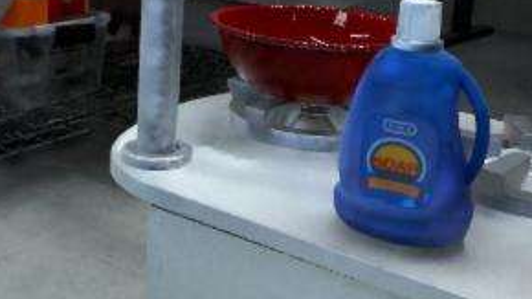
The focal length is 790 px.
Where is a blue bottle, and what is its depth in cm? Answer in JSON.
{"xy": [397, 178], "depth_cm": 39.5}
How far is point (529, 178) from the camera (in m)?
0.488
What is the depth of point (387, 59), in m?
0.391
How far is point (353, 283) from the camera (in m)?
0.402
